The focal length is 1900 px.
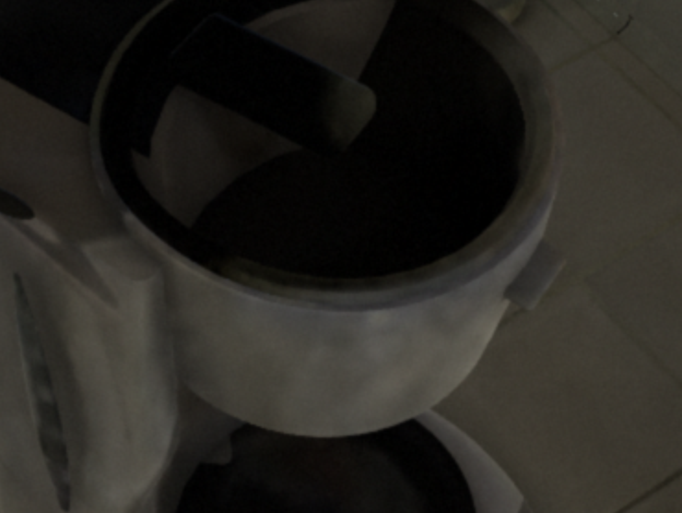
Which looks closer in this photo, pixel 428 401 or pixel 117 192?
pixel 117 192

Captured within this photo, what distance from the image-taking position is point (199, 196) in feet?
2.162

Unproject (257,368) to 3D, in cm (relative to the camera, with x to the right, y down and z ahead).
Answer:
(-2.6, 3.4, 58.3)

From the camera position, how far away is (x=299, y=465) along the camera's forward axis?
810mm

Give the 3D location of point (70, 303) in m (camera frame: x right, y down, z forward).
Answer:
(-0.084, 0.015, 0.593)

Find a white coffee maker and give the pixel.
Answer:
[321, 238]

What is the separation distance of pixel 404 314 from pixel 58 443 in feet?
0.505

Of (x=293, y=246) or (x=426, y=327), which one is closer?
(x=426, y=327)

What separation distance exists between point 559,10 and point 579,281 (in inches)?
7.38

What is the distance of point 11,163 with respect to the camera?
583mm

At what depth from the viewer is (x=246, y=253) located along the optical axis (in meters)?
0.658

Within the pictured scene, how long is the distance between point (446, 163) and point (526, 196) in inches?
3.84

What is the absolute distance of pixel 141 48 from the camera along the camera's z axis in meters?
0.604

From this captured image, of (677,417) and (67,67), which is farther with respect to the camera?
(677,417)

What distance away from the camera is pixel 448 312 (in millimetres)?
564

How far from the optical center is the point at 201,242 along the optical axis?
0.554 meters

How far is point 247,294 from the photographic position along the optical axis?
54.8cm

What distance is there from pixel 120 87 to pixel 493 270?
131 millimetres
